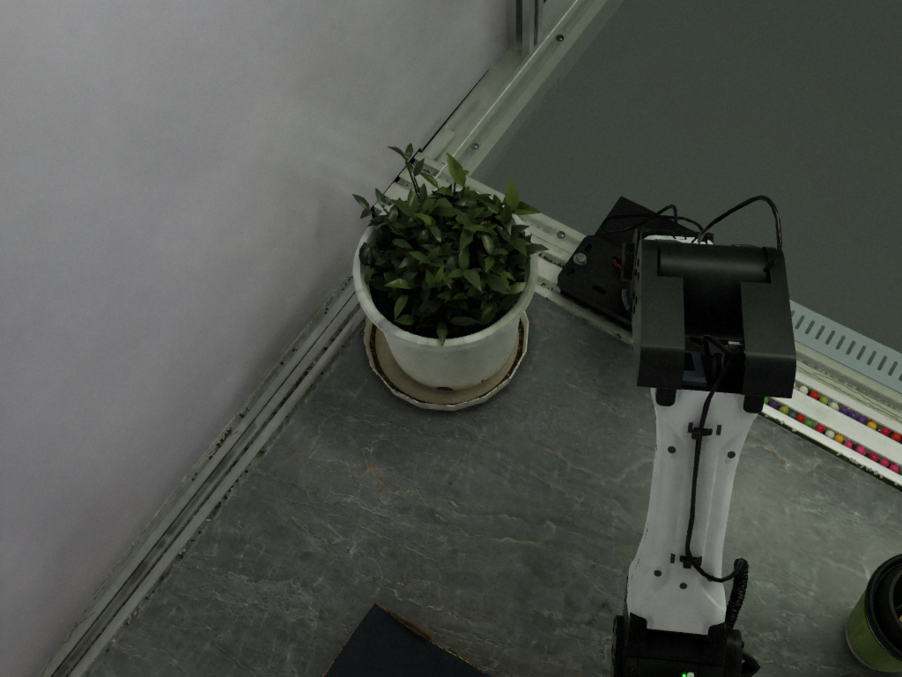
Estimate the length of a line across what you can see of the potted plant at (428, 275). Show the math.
Physical size ~ 16.7 cm
Endpoints: (354, 256), (529, 302)
Size in pixels = sqrt((529 - 354)**2 + (302 - 256)**2) = 181 px
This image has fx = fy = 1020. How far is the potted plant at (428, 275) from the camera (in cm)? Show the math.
Depth = focal length * physical size / size in pixels = 1020 * 16.7 / 181 = 94.1 cm
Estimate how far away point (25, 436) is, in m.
0.781
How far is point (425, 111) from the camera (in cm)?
114.0
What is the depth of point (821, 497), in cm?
95.7
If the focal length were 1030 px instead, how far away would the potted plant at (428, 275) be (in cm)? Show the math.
Depth = focal length * physical size / size in pixels = 1030 * 16.7 / 181 = 95.0 cm
